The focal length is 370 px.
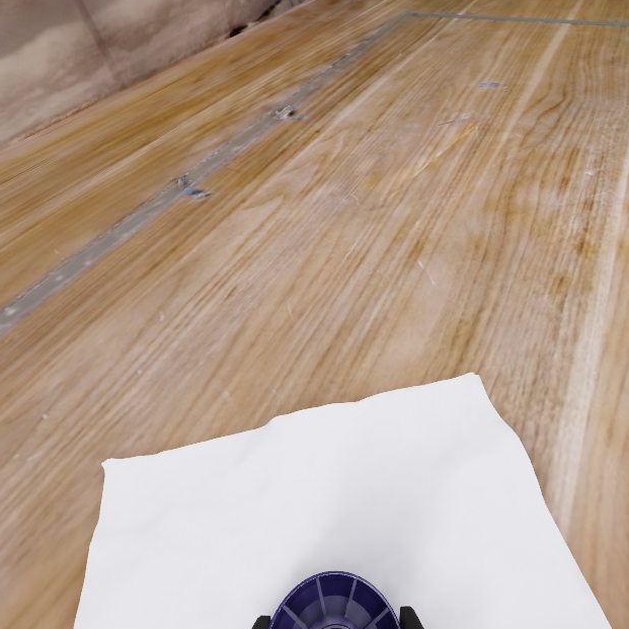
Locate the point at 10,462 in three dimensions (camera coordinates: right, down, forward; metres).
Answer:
(-0.158, 0.077, 0.211)

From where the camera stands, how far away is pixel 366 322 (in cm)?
23.6

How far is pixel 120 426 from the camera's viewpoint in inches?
8.46

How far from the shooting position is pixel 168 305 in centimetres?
26.9

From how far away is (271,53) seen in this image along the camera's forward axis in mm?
593

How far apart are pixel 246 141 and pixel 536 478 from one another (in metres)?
0.40

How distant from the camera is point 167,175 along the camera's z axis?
0.39 metres

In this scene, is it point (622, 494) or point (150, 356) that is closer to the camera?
point (622, 494)

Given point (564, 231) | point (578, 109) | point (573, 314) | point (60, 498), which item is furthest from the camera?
point (578, 109)

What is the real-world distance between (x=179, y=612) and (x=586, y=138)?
0.46 m

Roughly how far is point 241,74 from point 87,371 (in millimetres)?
490

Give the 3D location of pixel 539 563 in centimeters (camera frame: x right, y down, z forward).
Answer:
(9.2, 10.1, 14.6)

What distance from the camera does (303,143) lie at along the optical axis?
0.40 metres

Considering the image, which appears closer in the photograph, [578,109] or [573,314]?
[573,314]

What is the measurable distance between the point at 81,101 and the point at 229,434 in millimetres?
540

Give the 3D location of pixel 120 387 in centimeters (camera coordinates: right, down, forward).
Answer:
(-11.3, 4.2, 23.2)

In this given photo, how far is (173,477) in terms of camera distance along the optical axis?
0.19 m

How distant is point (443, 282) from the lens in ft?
0.81

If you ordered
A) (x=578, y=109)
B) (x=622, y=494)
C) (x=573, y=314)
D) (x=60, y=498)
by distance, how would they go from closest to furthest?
(x=622, y=494)
(x=60, y=498)
(x=573, y=314)
(x=578, y=109)

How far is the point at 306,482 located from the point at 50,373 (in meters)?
0.18

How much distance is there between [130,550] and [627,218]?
0.37 metres

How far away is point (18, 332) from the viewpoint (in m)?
0.27
